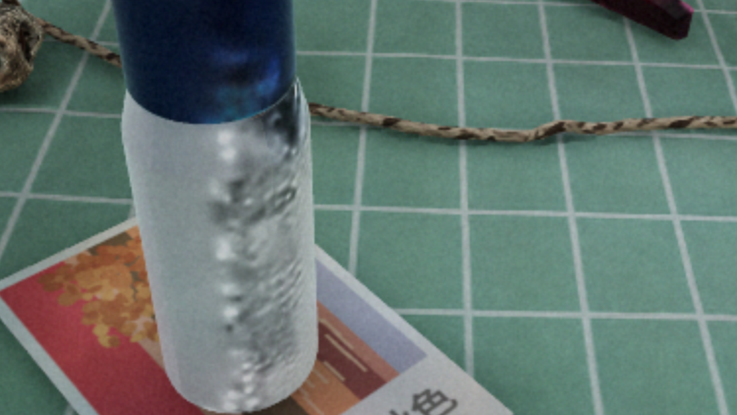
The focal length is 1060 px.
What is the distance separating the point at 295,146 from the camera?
261 millimetres

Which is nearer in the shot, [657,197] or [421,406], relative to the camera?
[421,406]

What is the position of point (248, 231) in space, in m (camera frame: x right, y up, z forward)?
(-0.029, -0.006, 0.266)

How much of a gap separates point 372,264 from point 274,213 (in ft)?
0.340

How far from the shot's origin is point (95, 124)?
41.8 cm

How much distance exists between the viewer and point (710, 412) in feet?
1.053

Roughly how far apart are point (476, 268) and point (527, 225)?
1.13 inches

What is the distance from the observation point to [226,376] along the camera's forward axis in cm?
30.4

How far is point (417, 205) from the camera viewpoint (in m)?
0.386

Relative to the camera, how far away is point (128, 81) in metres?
0.247

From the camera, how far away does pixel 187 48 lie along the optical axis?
0.229 m

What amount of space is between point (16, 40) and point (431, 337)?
0.197 meters

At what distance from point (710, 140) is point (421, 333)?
153 millimetres

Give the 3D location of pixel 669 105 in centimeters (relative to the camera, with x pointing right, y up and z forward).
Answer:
(12.5, 4.2, 42.9)

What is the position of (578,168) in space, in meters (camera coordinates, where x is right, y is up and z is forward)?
(0.081, 0.015, 0.401)

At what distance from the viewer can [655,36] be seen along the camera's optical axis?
465mm

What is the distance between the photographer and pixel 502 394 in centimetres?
32.7

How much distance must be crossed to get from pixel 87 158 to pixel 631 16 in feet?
0.798
